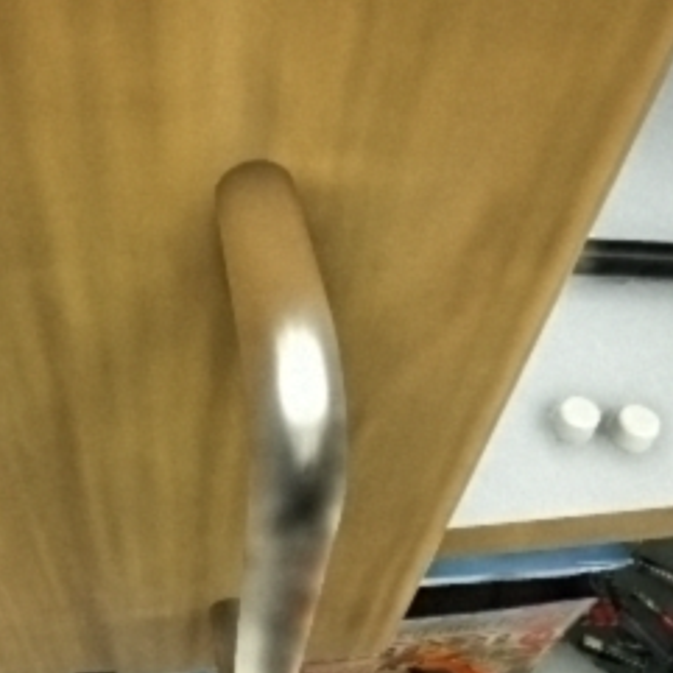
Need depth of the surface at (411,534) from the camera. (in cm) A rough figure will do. 14 cm
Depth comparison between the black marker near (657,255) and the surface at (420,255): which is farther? The black marker near (657,255)
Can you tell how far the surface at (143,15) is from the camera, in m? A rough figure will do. 0.06 m
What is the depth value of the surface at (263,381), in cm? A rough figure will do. 6 cm
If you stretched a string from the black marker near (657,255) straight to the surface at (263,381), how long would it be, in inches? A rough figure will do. 8 in
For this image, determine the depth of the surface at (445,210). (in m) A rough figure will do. 0.08 m
